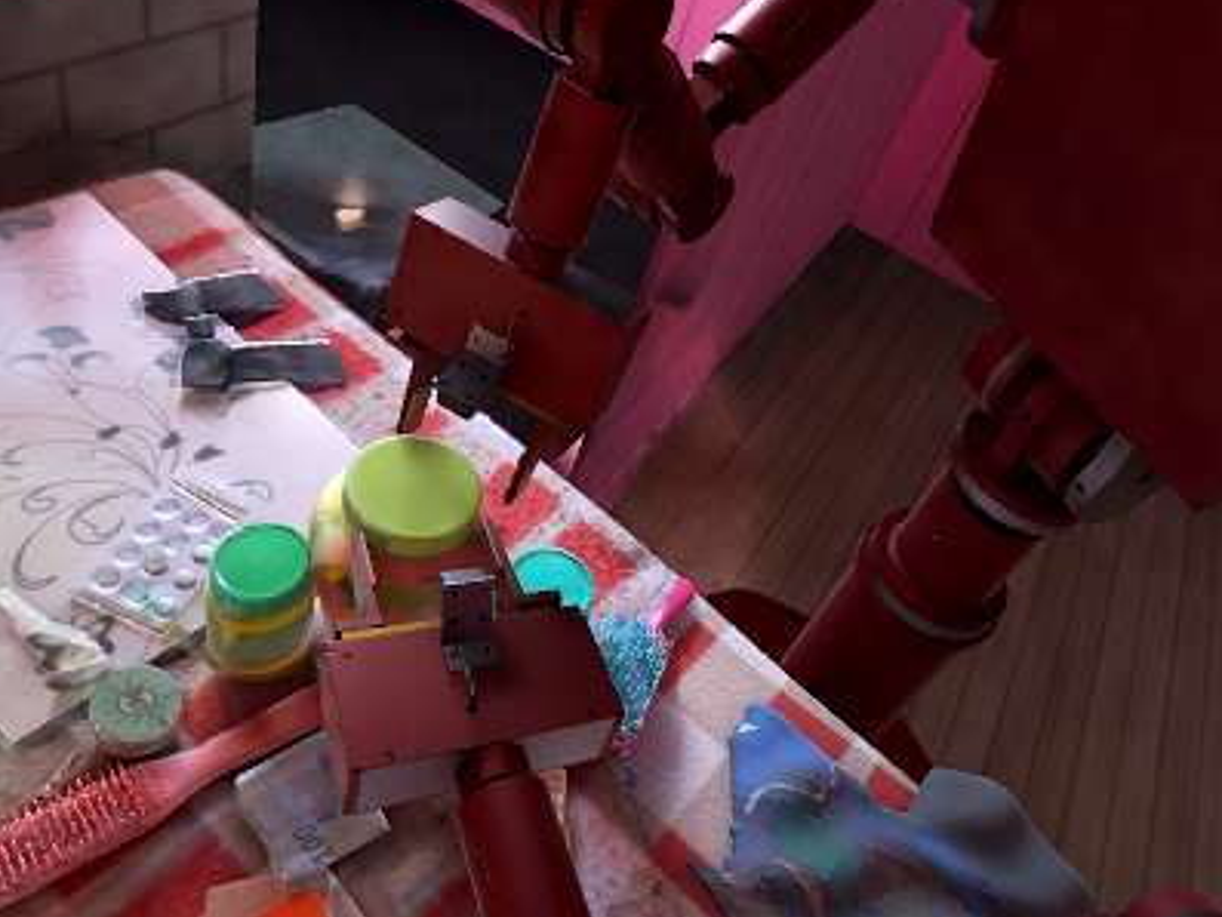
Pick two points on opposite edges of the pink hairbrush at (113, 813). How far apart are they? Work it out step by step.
Physical size ≈ 3.7 cm
Opposite edges: (97, 781), (126, 839)
Apparent size = √((126 - 97)² + (839 - 781)²) = 65 px
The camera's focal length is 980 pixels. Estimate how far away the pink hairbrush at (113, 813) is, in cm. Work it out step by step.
Distance = focal length · physical size / apparent size = 980 · 3.7 / 65 = 55.8 cm
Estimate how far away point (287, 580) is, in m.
0.587
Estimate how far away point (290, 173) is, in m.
2.149
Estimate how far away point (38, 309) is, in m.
0.774
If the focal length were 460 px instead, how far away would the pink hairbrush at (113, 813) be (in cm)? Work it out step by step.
Distance = focal length · physical size / apparent size = 460 · 3.7 / 65 = 26.2 cm
